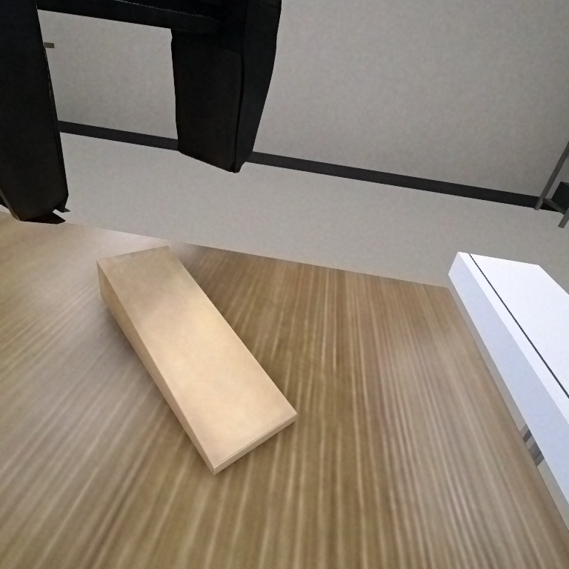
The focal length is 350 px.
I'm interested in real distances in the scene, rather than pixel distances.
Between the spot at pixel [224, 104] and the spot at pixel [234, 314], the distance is 8cm.
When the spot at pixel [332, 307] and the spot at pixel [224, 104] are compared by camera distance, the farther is the spot at pixel [332, 307].
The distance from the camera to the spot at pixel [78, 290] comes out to 15cm.
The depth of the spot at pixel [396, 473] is 10cm.
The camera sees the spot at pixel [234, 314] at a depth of 15cm.
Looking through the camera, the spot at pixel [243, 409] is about 10cm away.
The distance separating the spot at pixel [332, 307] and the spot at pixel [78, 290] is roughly 11cm.
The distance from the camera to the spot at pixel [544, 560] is 8cm.
